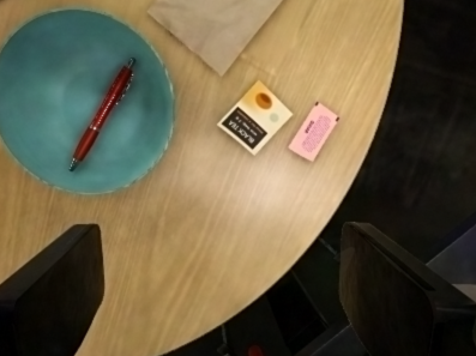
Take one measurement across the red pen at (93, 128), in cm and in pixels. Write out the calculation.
Actual span: about 13.7 cm
Edges: (69, 170), (135, 59)
Apparent span = sqrt((135 - 69)^2 + (170 - 59)^2) = 129 px
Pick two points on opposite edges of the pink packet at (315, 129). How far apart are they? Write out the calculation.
Actual span: about 6.2 cm
Edges: (299, 155), (328, 110)
Apparent span = sqrt((328 - 299)^2 + (155 - 110)^2) = 54 px
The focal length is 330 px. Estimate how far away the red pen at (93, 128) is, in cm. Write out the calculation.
Depth = focal length * actual span / apparent span = 330 * 13.7 / 129 = 35.0 cm
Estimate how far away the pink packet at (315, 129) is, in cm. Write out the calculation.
Depth = focal length * actual span / apparent span = 330 * 6.2 / 54 = 37.9 cm
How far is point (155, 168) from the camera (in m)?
0.397
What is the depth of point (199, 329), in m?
0.438
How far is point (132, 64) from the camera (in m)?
0.354
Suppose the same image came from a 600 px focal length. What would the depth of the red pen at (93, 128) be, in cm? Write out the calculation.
Depth = focal length * actual span / apparent span = 600 * 13.7 / 129 = 63.7 cm
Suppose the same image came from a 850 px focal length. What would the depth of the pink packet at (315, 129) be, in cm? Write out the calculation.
Depth = focal length * actual span / apparent span = 850 * 6.2 / 54 = 97.6 cm
